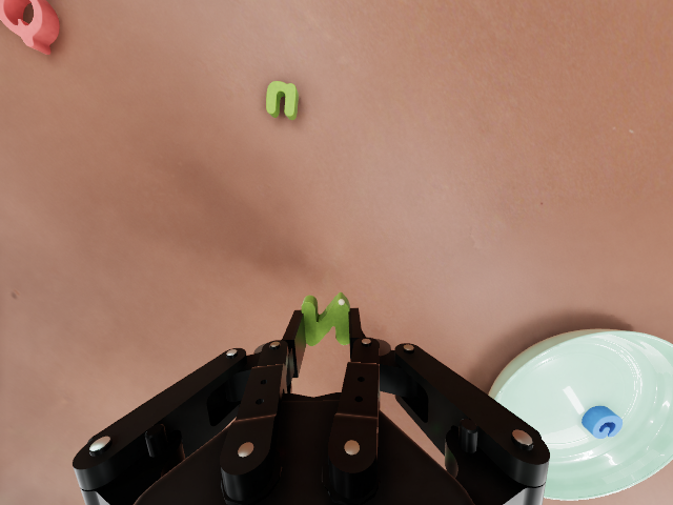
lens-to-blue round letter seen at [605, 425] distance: 26.0 cm
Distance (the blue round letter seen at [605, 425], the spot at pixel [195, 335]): 42.9 cm
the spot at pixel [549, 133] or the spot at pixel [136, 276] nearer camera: the spot at pixel [549, 133]
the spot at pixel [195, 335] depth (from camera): 25.7 cm
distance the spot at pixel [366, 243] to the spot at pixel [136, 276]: 22.0 cm
